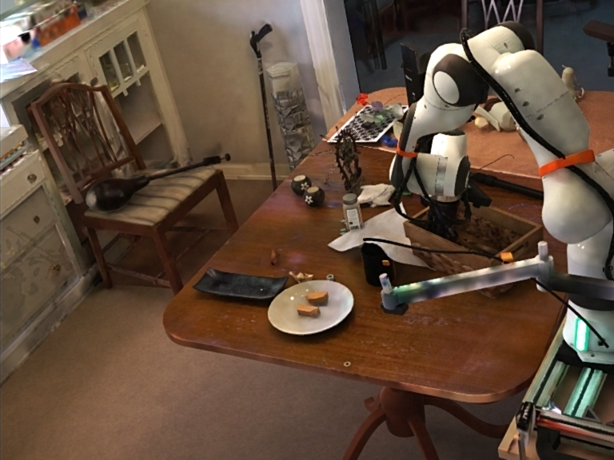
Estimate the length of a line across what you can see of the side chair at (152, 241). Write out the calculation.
True size ≈ 66.7 cm
Opposite edges: (97, 261), (234, 213)
Apparent size = √((234 - 97)² + (261 - 213)²) = 145 px
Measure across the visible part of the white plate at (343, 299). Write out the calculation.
True size ≈ 21.9 cm
Opposite edges: (268, 318), (353, 296)
Apparent size = √((353 - 268)² + (318 - 296)²) = 88 px
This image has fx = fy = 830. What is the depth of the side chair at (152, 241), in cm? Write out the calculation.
Distance from the camera = focal length · true size / apparent size = 830 · 66.7 / 145 = 381.8 cm
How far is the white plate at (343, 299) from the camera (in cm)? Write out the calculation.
Distance from the camera = focal length · true size / apparent size = 830 · 21.9 / 88 = 206.6 cm
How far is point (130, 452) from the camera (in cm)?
295.2
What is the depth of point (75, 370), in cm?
342.5
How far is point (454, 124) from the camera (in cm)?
174.1
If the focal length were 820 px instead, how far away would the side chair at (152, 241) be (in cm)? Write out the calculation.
Distance from the camera = focal length · true size / apparent size = 820 · 66.7 / 145 = 377.2 cm
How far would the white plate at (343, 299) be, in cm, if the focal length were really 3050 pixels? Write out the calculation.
Distance from the camera = focal length · true size / apparent size = 3050 · 21.9 / 88 = 759.0 cm
